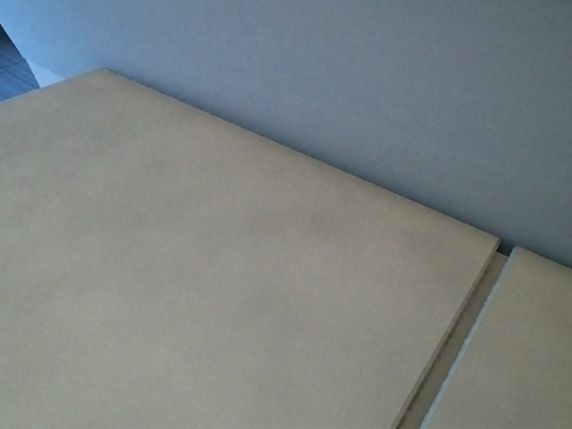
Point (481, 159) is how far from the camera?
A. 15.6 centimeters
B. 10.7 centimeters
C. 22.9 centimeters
B
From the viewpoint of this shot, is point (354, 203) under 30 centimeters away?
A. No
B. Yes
B
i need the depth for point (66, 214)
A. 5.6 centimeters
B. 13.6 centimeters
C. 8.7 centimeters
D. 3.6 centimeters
B
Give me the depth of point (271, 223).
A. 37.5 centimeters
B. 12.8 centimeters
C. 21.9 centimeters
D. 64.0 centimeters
B
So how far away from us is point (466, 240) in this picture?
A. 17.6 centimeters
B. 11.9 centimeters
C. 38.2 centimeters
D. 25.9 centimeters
B
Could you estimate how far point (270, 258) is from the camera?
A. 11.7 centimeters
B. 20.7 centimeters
A
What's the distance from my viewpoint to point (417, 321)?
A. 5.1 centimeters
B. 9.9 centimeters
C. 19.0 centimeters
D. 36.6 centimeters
B
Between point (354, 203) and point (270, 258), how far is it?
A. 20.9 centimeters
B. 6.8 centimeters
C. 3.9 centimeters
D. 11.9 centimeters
C
